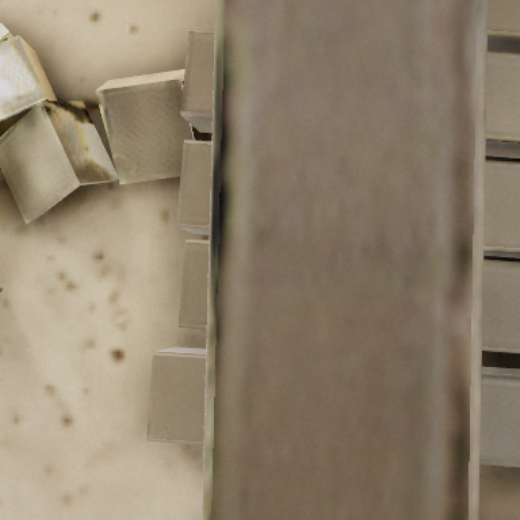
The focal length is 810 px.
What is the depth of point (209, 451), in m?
0.066
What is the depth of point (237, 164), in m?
0.067
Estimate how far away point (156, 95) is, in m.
0.220
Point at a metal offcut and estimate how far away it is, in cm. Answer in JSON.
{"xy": [50, 169], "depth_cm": 22.2}
